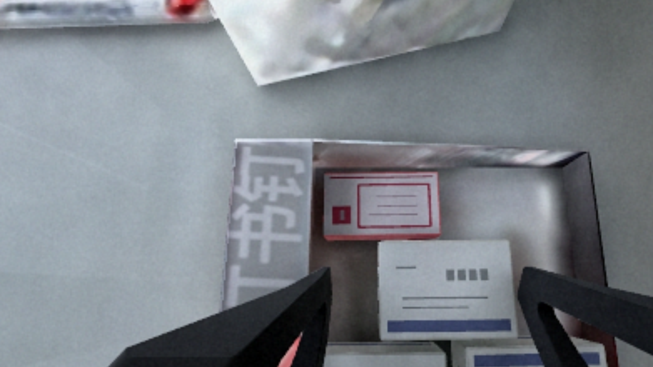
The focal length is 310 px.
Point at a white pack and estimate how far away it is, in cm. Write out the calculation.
Pixel: (478, 297)
Endpoints: (379, 290), (513, 290)
Size in the image = 513 − 379 = 134 px
True size ≈ 5.3 cm
Depth = focal length × true size / size in the image = 310 × 5.3 / 134 = 12.3 cm
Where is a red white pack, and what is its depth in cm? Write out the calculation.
Pixel: (366, 197)
Endpoints: (323, 206), (439, 206)
Size in the image = 439 − 323 = 116 px
True size ≈ 5.3 cm
Depth = focal length × true size / size in the image = 310 × 5.3 / 116 = 14.2 cm
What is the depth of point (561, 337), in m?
0.102
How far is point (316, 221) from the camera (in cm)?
15.5
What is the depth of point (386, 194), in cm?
14.5
